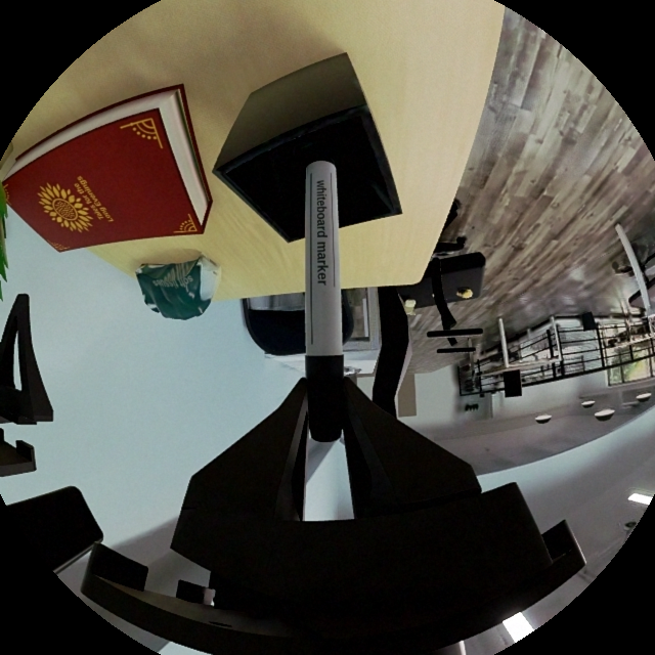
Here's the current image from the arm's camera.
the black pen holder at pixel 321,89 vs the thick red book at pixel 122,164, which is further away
thick red book
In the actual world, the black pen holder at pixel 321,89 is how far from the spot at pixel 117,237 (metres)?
0.305
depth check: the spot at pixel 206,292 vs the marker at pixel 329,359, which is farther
spot at pixel 206,292
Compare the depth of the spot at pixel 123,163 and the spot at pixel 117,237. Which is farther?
spot at pixel 117,237
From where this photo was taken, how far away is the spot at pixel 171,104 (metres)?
0.122
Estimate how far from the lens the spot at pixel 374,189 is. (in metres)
0.163
